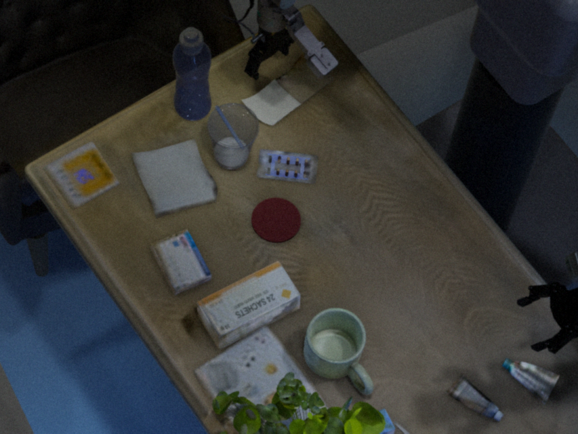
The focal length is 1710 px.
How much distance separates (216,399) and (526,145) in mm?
827

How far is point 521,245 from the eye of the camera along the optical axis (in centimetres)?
357.0

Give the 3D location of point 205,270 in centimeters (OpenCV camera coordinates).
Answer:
(-14.5, 9.3, 297.7)

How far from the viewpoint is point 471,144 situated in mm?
3217

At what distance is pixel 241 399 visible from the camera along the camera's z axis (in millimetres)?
2817

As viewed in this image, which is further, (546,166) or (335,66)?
(546,166)

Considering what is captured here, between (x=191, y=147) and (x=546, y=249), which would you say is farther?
(x=546, y=249)

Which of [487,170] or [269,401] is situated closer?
[269,401]

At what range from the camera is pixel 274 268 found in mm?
2957

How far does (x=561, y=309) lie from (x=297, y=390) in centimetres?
43.5

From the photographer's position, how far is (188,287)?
117.14 inches

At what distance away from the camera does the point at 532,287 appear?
2.691 m

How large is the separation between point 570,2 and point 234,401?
2.758 feet

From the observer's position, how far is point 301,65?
3.202 metres

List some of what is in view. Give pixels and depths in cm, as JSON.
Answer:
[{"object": "red coaster", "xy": [274, 221], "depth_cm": 305.2}, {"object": "clear plastic cup", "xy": [238, 157], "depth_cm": 304.6}, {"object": "green plant", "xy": [288, 390], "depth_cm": 271.2}, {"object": "small squeeze tube", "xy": [462, 384], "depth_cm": 293.3}, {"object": "light green mug", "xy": [335, 340], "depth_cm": 295.0}]

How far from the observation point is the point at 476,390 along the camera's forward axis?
2929 millimetres

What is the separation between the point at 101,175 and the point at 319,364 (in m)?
0.541

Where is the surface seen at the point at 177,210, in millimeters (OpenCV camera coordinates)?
(-200, -11, 3052)
